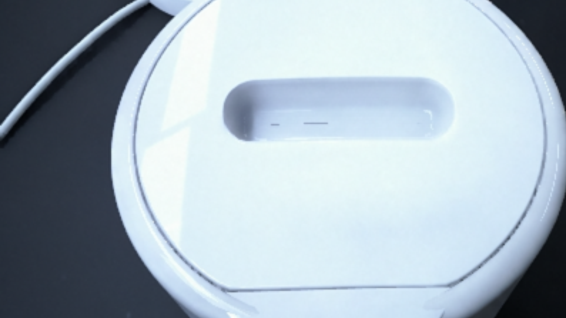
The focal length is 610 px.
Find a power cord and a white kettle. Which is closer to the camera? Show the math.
Power cord: pixel (93, 37), depth: about 39.7 cm
White kettle: pixel (395, 177), depth: about 15.1 cm
Depths: 15.1 < 39.7
Answer: white kettle
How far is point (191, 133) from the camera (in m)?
0.158
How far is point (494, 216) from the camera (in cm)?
14.9
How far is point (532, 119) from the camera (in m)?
0.161
